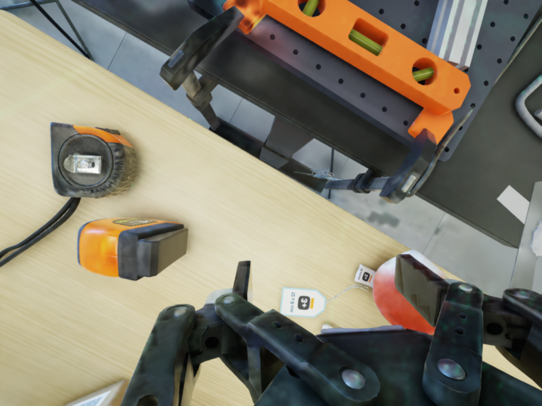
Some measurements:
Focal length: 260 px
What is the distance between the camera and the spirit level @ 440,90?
0.233 meters

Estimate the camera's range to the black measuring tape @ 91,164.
0.250 meters

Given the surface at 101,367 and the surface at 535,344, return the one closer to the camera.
the surface at 535,344

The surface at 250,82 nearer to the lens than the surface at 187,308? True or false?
false

